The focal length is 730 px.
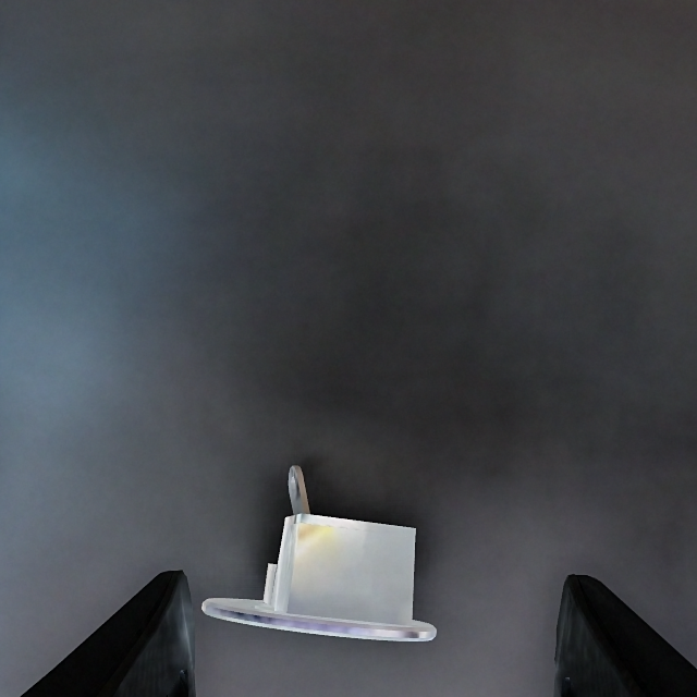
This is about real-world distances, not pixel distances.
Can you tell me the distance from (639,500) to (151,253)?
0.085m

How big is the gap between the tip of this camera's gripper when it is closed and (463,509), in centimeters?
2.8

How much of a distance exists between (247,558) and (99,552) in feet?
0.079

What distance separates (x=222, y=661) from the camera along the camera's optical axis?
4.91 inches

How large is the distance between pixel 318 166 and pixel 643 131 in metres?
0.045

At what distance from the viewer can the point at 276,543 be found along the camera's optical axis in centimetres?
11.8

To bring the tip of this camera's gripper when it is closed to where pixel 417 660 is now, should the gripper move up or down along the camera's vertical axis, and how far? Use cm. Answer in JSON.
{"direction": "down", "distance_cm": 1.8}

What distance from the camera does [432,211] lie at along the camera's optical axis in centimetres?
10.4

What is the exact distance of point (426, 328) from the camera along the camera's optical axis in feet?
0.356

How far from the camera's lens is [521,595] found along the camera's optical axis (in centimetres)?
12.1

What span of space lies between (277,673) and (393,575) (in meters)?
0.041

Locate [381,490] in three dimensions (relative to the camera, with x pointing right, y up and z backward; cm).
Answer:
(0.5, -2.3, -11.6)

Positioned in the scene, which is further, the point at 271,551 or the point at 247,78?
the point at 271,551

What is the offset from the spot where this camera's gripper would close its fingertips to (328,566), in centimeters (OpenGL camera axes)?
(-0.5, 0.6, -0.1)

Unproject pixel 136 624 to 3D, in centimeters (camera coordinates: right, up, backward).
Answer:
(-2.3, -3.1, -8.1)

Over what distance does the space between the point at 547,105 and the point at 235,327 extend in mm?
54

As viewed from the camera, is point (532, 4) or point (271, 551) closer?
point (532, 4)

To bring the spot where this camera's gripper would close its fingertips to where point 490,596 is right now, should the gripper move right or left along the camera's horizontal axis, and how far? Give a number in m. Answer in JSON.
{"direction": "right", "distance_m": 0.021}

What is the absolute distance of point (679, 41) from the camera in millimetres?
97

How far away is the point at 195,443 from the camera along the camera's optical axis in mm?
113

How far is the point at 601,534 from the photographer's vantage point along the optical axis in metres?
0.118

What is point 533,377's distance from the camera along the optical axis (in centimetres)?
11.1

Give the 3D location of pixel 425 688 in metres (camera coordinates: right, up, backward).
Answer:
(0.013, -0.059, -0.127)
